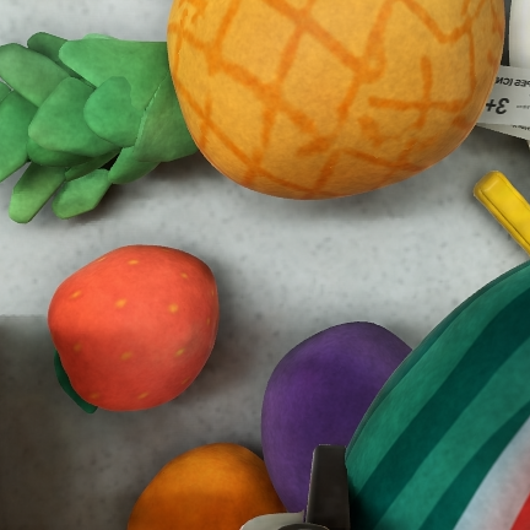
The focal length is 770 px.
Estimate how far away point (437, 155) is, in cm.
22.2
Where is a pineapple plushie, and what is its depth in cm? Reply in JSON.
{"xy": [414, 65], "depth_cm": 19.5}
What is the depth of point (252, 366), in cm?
29.3
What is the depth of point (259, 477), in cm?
27.4
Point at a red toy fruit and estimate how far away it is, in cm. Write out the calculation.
Position in the image: (150, 303)
Endpoints: (51, 339), (219, 315)
Size in pixels = sqrt((219 - 51)**2 + (339 - 315)**2) = 170 px
Real size ~ 5.3 cm
Depth = focal length * real size / size in pixels = 770 * 5.3 / 170 = 24.0 cm
